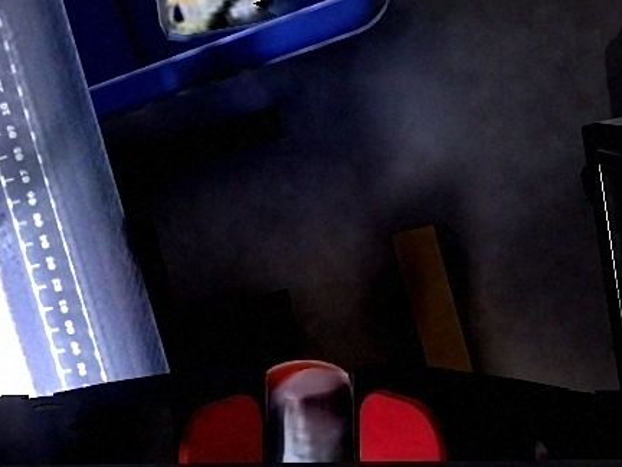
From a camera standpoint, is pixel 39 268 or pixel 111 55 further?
pixel 111 55

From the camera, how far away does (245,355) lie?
40.07 inches

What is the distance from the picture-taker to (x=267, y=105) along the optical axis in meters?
1.00

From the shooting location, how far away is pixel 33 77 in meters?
0.26

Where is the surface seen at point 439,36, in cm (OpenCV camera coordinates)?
(19.1, -29.2, 93.7)

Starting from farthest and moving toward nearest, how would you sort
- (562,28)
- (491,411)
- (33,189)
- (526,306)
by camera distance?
(526,306) > (562,28) > (33,189) > (491,411)

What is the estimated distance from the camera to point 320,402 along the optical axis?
18.3 centimetres

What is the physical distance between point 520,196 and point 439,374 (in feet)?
2.74

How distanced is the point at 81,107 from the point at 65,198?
4.3cm

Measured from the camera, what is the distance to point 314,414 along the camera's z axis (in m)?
0.18

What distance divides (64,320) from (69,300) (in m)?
0.01

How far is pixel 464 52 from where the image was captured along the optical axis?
937 millimetres

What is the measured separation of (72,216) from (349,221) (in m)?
0.76

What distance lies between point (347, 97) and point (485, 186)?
0.25 metres

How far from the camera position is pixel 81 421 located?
0.13 meters

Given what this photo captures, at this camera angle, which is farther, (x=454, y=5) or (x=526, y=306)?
(x=526, y=306)

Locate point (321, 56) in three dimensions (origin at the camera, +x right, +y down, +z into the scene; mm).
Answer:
(16, -274, 970)

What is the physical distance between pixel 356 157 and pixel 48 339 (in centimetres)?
75.4

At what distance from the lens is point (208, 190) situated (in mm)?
1044

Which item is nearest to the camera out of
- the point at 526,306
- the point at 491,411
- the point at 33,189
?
the point at 491,411

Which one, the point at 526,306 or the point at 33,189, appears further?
the point at 526,306

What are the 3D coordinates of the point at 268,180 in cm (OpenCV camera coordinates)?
(-6.9, -8.6, 102.4)

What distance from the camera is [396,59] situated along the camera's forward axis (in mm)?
954
